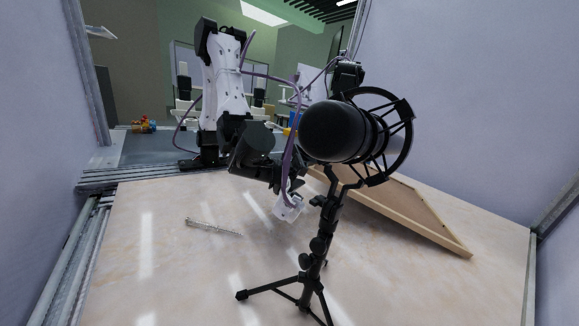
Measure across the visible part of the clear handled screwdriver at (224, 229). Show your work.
Actual size ≈ 13.7 cm
Opposite edges: (185, 220), (246, 235)
Size in pixels = sqrt((246 - 185)^2 + (235 - 220)^2) = 63 px
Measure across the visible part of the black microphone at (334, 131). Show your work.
Actual size ≈ 4.2 cm
Opposite edges: (329, 161), (341, 101)
Size in pixels = sqrt((341 - 329)^2 + (161 - 101)^2) = 61 px
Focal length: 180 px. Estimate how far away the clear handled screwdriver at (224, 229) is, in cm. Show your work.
Depth = focal length * actual size / size in pixels = 180 * 13.7 / 63 = 39.1 cm
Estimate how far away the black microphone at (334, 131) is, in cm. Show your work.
Depth = focal length * actual size / size in pixels = 180 * 4.2 / 61 = 12.4 cm
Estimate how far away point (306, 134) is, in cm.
12.5
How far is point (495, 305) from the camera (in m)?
0.327
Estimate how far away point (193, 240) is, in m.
0.353
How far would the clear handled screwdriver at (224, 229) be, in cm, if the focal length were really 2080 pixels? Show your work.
Depth = focal length * actual size / size in pixels = 2080 * 13.7 / 63 = 452.3 cm
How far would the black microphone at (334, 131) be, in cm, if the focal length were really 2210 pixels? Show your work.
Depth = focal length * actual size / size in pixels = 2210 * 4.2 / 61 = 152.2 cm
